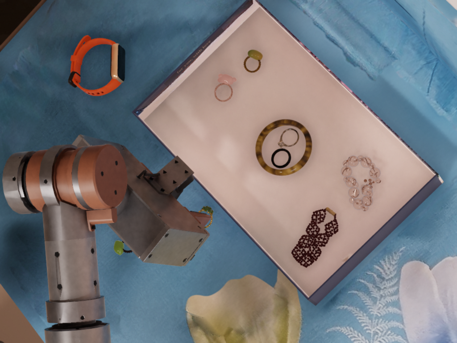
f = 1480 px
What's the distance from my viewpoint to the clear bead bracelet at (360, 202)? No need to be exact.
5 ft

What's the distance from my viewpoint to the orange smart watch? No need to be exact.
6 ft

What's the distance from my viewpoint to the dark red beaded bracelet at (298, 260)? No need to be exact.
5 ft

What's the distance from my viewpoint to the mottled brown bangle? No need to be exact.
5 ft

What's the distance from my viewpoint to the pink ring at (228, 81)? No need to be exact.
5 ft

Width of the orange smart watch greater than 0.3 ft?
no

More than 0.4 ft wide: is that true of the mottled brown bangle?
no

